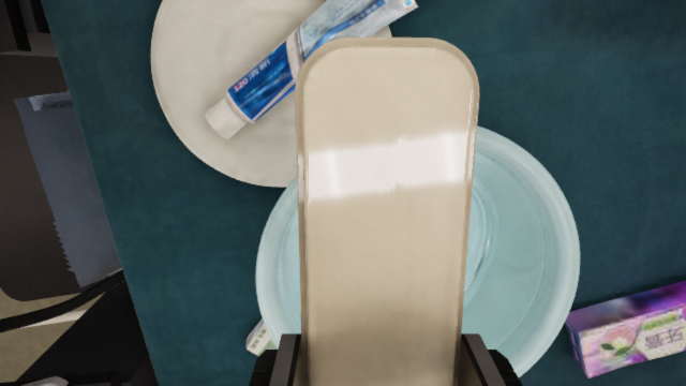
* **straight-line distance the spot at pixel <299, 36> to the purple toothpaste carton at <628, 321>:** 40.9 cm
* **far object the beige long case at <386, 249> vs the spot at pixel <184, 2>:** the spot at pixel <184, 2>
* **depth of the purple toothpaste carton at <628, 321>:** 43.4 cm
